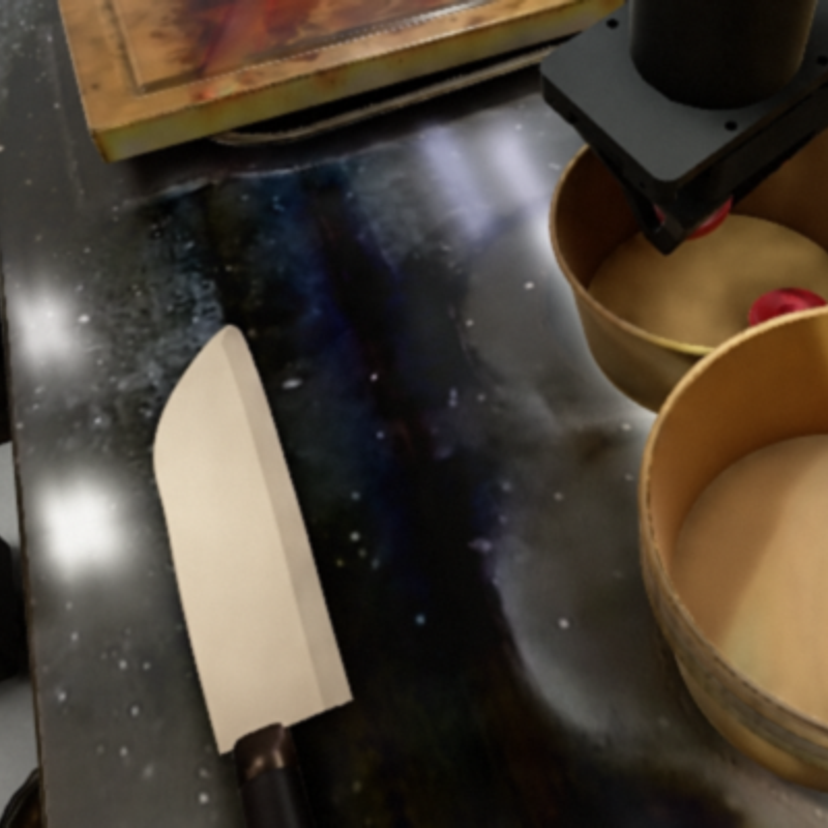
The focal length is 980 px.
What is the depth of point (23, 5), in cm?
61.7
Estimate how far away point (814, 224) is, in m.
0.438
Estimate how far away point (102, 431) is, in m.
0.421
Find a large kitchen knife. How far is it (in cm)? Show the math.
Pixel: (247, 524)
Edges: (182, 600), (314, 565)
Span in the image = sqrt((314 - 182)^2 + (600 - 565)^2) = 137 px
Actual span: about 5.1 cm
Distance = focal length * actual span / span in the image = 980 * 5.1 / 137 = 36.5 cm
